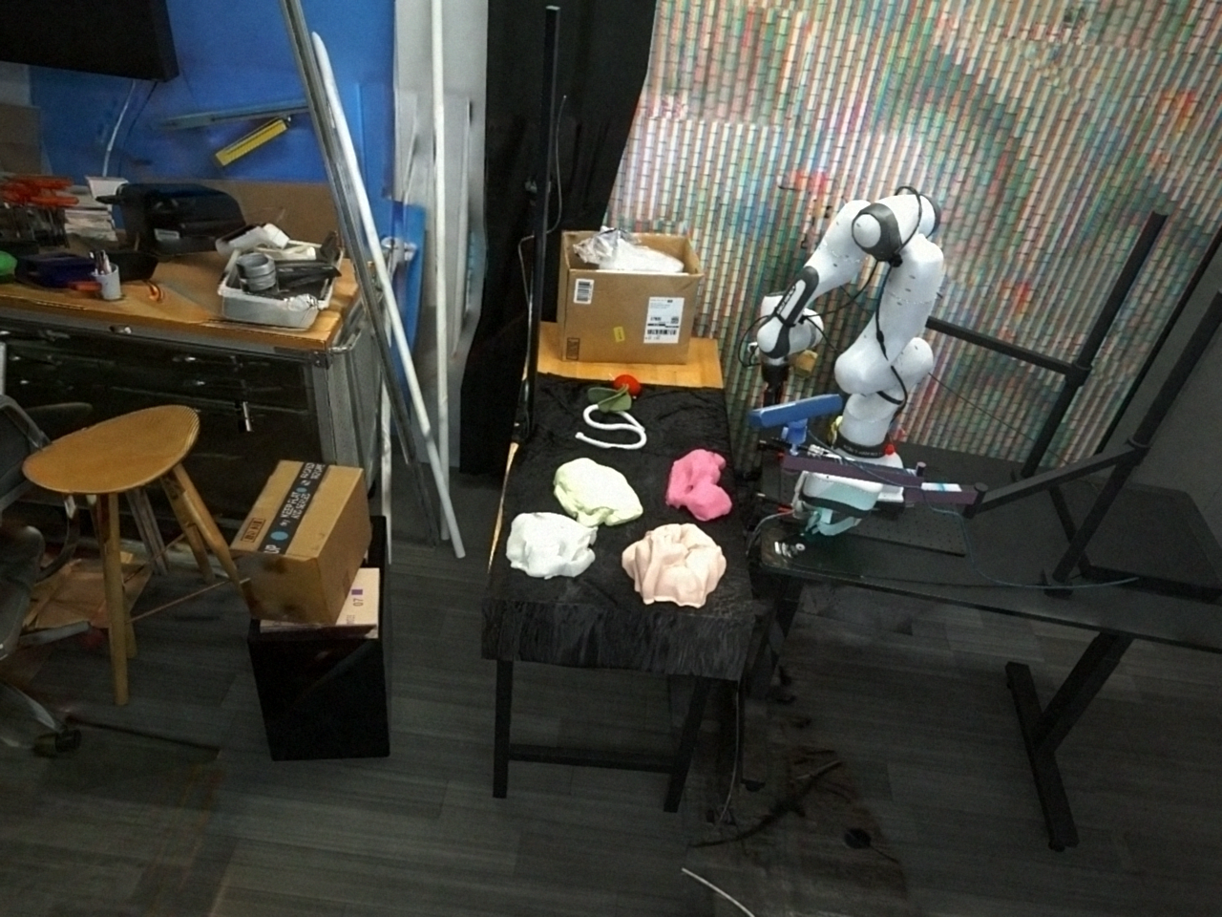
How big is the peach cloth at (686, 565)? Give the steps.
Actual size ≈ 23.8 cm
Opposite edges: (622, 565), (725, 565)
Apparent size = 725 − 622 = 103 px
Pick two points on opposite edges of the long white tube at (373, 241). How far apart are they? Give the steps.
Actual size ≈ 176.3 cm
Opposite edges: (315, 32), (462, 556)
Apparent size = √((462 − 315)² + (556 − 32)²) = 544 px
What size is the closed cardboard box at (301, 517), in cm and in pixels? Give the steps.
Actual size ≈ 41.2 cm
Opposite edges: (292, 622), (307, 461)
Apparent size = √((307 − 292)² + (622 − 461)²) = 162 px
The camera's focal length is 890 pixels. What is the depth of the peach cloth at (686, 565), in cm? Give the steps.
Distance from the camera = focal length × actual size / apparent size = 890 × 23.8 / 103 = 205.7 cm
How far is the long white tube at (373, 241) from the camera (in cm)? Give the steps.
Distance from the camera = focal length × actual size / apparent size = 890 × 176.3 / 544 = 288.4 cm
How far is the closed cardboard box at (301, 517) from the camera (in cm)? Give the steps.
Distance from the camera = focal length × actual size / apparent size = 890 × 41.2 / 162 = 226.3 cm
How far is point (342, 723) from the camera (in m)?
2.459
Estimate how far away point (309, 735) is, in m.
2.477
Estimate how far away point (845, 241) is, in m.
1.985
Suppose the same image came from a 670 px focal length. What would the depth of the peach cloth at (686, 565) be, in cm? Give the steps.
Distance from the camera = focal length × actual size / apparent size = 670 × 23.8 / 103 = 154.8 cm
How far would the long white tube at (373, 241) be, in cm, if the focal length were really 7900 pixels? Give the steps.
Distance from the camera = focal length × actual size / apparent size = 7900 × 176.3 / 544 = 2560.2 cm
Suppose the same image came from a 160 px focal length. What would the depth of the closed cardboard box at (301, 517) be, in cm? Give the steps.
Distance from the camera = focal length × actual size / apparent size = 160 × 41.2 / 162 = 40.7 cm
